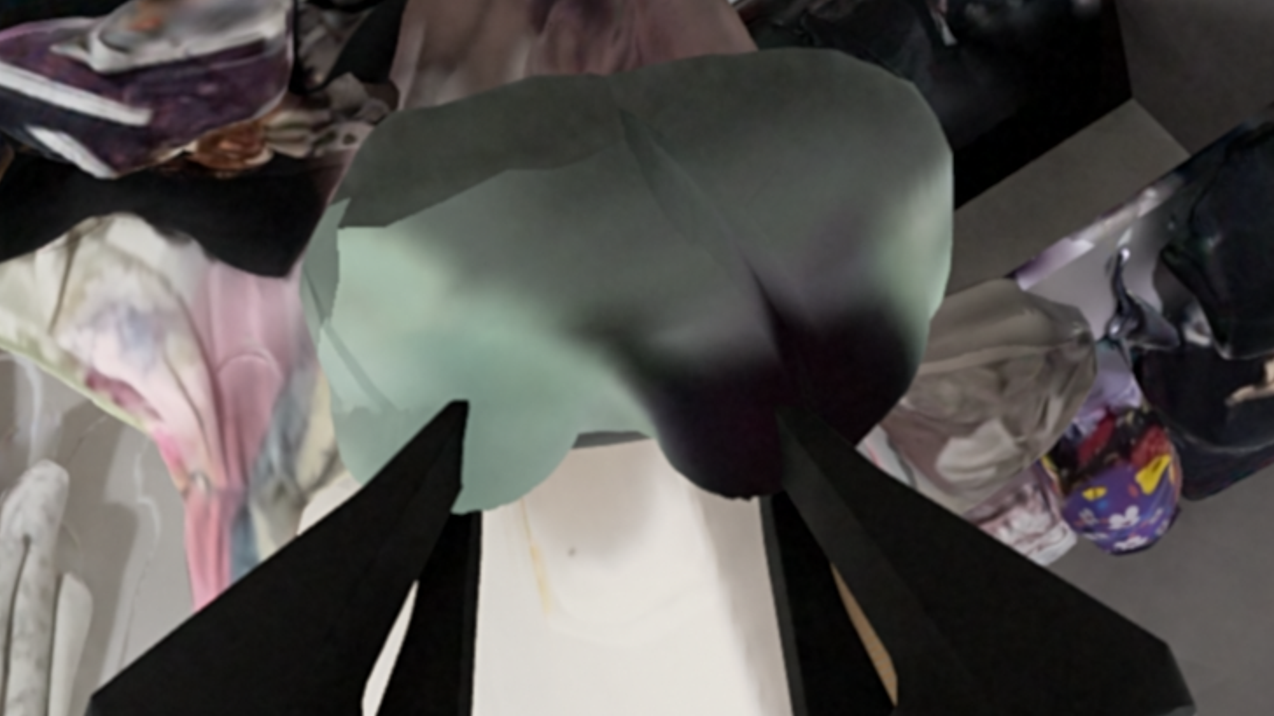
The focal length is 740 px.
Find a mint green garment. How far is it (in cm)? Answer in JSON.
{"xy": [629, 319], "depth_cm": 10.2}
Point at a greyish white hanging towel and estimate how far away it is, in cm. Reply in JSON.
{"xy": [14, 683], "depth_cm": 50.9}
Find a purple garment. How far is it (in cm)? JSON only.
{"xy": [161, 51], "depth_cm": 29.0}
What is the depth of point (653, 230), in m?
0.094
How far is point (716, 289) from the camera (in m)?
0.101
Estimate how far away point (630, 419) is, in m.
0.116
